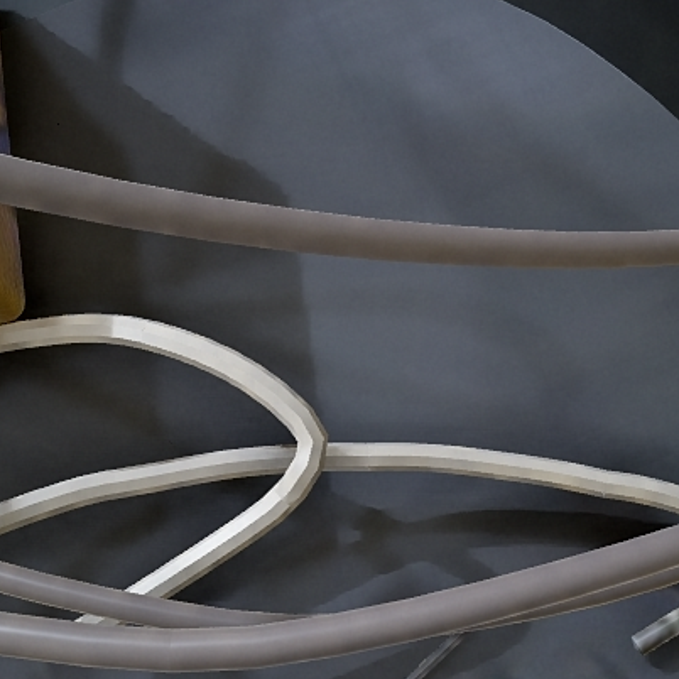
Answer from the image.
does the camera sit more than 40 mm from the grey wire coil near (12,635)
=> Yes.
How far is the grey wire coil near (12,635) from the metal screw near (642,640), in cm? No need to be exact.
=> About 10 cm.
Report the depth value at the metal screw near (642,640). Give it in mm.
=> 144 mm or so.
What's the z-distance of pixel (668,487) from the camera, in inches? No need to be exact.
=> That's 6 in.
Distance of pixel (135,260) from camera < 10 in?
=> Yes.
